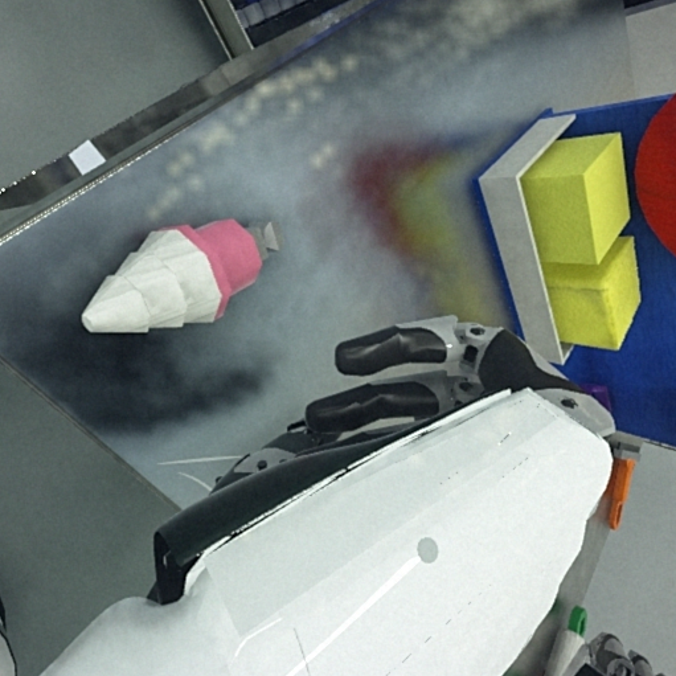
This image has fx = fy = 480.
Q: What depth would a depth sensor at the camera report for the cone brush located at (196, 259)? Reply in plain English.
A: About 14.7 centimeters from the camera.
Q: What's nearer the camera in this picture, the surface at (435, 50) or the surface at (132, 507)? Reply in plain English.
A: That's the surface at (435, 50).
Q: Find the depth of the surface at (490, 589). Reply in plain English.
A: Close to 7.5 centimeters.
Q: What's the additional depth of the surface at (42, 492) compared with the surface at (591, 499)? Reply in plain English.
A: Roughly 78.0 centimeters farther from the camera.
Q: Who's farther from the camera here, the surface at (138, 450) or the surface at (548, 162)? Reply in plain English.
A: It's the surface at (548, 162).
